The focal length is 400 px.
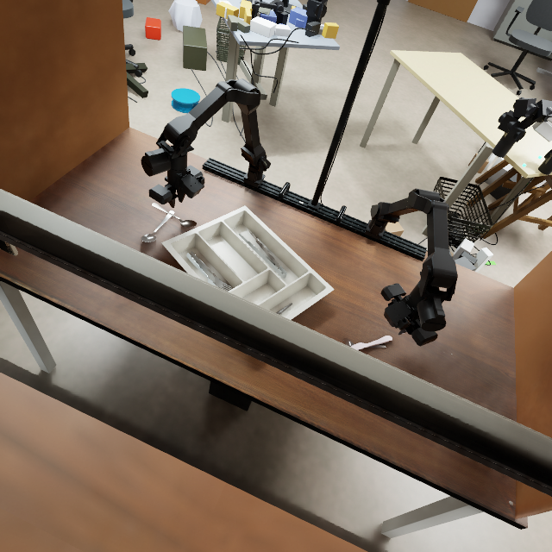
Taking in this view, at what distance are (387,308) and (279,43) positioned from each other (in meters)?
2.056

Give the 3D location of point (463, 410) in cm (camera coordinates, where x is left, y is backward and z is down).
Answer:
(-31.6, -67.5, 22.7)

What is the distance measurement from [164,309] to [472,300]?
1117 mm

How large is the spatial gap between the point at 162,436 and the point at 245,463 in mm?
351

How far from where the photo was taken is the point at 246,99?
45.46 inches

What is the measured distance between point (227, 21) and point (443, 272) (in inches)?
89.06

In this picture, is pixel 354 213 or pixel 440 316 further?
pixel 354 213

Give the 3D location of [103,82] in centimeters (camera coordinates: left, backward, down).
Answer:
(58.7, -136.2, -65.8)

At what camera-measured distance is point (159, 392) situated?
1.726m

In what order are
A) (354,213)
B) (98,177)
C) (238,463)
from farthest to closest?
(354,213), (238,463), (98,177)

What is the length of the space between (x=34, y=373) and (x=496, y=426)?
171.4 cm

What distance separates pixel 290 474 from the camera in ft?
5.323

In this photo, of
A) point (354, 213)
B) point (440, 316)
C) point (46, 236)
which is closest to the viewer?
point (46, 236)

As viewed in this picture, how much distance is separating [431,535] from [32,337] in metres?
1.711

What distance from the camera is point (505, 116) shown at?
6.443 ft

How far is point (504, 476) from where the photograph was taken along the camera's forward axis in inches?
40.24

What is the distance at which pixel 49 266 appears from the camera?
1.147 m

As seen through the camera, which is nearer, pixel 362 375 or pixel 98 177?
pixel 362 375

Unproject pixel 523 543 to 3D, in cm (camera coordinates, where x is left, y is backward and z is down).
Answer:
(-100.8, -163.1, 108.9)

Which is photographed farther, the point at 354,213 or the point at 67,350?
the point at 354,213

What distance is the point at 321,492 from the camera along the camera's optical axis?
1603 mm

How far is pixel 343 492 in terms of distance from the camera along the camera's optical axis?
5.311ft

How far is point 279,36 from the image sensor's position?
2497 mm
